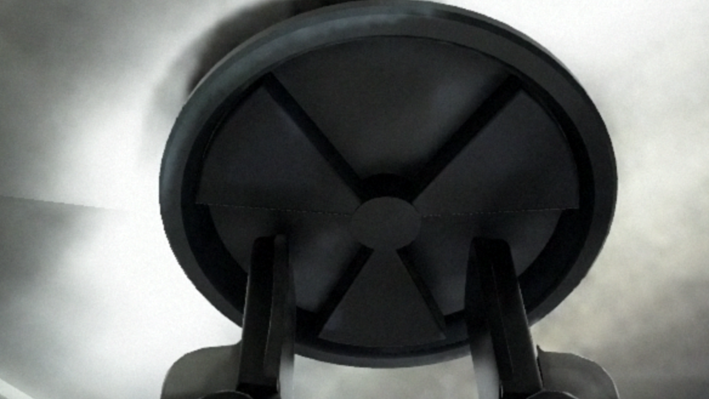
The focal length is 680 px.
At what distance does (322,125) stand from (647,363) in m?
0.114

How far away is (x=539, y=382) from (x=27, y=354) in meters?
0.135

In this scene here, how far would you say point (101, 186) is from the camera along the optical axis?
145 mm

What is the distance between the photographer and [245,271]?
154mm

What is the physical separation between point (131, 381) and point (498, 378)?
4.53 inches

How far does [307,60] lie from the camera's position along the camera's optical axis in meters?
0.122

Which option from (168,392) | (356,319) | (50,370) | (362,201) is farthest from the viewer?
(50,370)

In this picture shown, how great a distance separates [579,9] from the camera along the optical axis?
12.0 centimetres

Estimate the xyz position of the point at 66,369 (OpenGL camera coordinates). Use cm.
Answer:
(-7.7, -4.5, -18.1)

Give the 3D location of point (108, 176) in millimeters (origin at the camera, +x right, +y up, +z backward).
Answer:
(-52, 5, -143)

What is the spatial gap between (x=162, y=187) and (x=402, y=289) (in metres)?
0.055

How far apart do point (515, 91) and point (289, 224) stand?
56 mm

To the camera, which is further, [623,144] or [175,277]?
[175,277]

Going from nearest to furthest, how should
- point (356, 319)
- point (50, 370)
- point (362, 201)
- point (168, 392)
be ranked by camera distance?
1. point (168, 392)
2. point (362, 201)
3. point (356, 319)
4. point (50, 370)

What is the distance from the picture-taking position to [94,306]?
16.6 cm

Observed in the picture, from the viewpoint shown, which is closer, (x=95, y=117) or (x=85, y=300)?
(x=95, y=117)

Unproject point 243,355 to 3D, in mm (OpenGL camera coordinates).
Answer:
(-18, -26, -111)

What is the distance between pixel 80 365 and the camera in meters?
0.180

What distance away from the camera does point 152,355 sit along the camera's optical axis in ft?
0.582

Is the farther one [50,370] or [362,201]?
[50,370]

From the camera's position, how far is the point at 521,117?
12.0cm

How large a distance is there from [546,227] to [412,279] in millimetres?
31

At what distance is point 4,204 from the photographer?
0.148 meters
